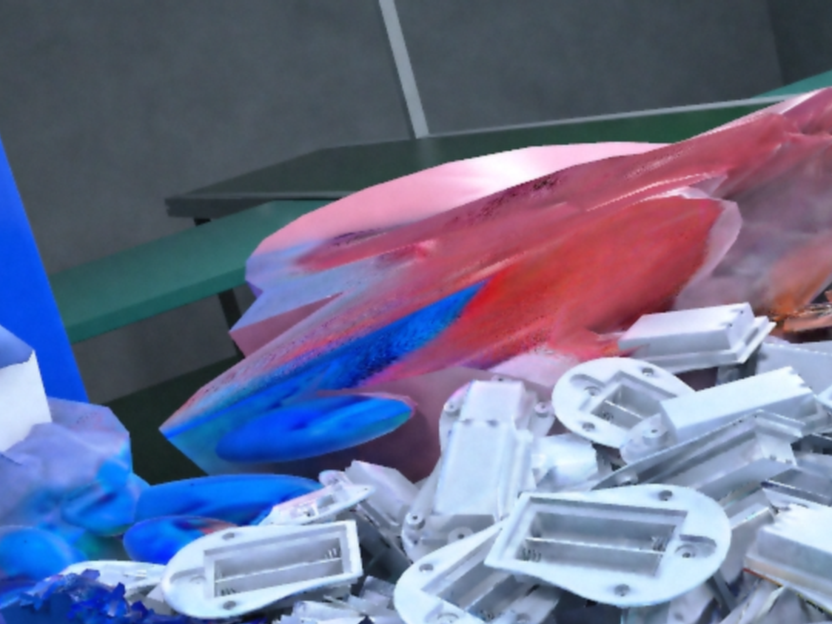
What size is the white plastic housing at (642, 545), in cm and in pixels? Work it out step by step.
Actual size: about 8.3 cm
Edge pixels: (487, 555), (730, 540)
Size in the image = sqrt((730 - 487)^2 + (555 - 540)^2) = 243 px
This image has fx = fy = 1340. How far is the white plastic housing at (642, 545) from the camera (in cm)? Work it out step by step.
Depth = focal length * actual size / size in the image = 1340 * 8.3 / 243 = 45.8 cm
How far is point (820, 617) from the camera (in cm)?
44.7
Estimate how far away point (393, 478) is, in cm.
65.5
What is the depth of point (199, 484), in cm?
72.5
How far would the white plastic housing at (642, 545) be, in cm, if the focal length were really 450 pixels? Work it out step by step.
Depth = focal length * actual size / size in the image = 450 * 8.3 / 243 = 15.4 cm
